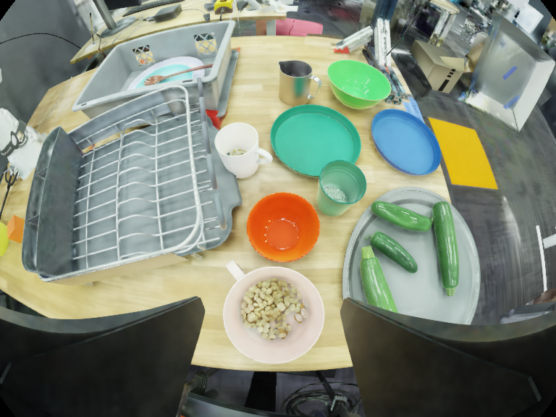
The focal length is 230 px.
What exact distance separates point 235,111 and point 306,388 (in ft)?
3.795

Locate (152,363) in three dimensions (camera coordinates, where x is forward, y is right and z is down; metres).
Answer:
(0.051, -0.037, 0.046)

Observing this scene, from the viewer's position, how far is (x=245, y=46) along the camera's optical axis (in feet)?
1.968

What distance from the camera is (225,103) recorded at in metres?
0.480

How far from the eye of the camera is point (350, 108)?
0.500m

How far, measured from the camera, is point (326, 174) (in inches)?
14.64

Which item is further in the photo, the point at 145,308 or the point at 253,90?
the point at 253,90

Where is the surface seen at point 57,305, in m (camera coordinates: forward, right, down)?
(0.321, -0.503, 0.221)

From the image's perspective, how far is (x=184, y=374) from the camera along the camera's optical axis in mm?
69

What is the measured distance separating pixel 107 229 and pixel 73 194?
124mm

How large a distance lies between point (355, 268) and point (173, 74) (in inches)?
25.35

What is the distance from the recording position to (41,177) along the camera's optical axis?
0.935ft

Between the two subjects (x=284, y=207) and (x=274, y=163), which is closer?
(x=284, y=207)

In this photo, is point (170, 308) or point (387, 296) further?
point (387, 296)

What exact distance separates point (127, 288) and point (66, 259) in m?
0.135

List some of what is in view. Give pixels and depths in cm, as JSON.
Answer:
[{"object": "wooden spoon", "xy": [153, 82], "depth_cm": 53.2}, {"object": "dish rack", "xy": [160, 177], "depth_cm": 39.8}, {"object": "pink bowl", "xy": [259, 349], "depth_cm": 28.3}, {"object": "red bowl", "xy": [274, 214], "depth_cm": 39.3}, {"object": "green plate", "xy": [303, 150], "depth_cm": 44.8}, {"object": "long green vegetable", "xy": [368, 270], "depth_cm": 33.2}]

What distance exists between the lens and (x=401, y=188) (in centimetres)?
41.3

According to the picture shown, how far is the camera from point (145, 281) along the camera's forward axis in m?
0.356
